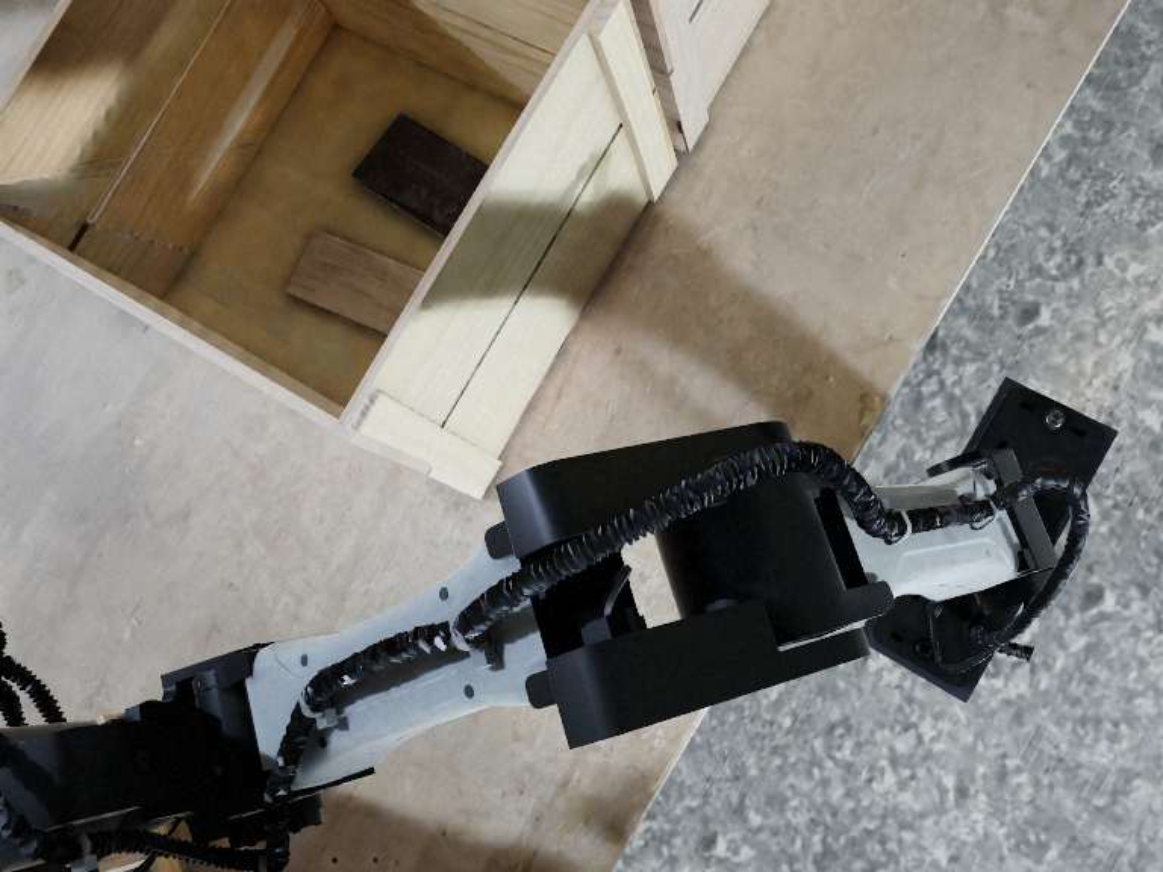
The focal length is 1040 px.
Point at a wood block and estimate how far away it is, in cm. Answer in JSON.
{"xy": [359, 300], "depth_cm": 83.4}
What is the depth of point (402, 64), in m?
0.878
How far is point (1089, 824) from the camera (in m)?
1.341
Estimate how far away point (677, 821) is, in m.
1.470
